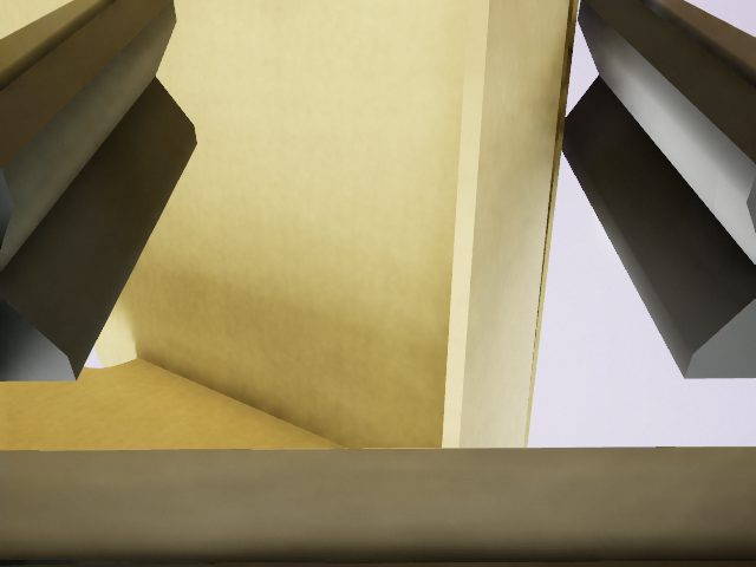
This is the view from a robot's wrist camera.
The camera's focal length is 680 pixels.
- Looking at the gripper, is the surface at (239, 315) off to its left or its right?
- Left.
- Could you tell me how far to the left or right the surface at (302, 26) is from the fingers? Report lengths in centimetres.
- Left 1.2 centimetres.
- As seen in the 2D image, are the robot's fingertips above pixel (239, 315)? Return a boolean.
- True.
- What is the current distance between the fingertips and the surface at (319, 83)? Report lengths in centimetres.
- 1.4 centimetres.
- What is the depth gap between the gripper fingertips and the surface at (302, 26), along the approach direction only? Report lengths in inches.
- 0.5 inches.
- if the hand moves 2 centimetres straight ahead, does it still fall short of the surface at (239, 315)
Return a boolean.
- False
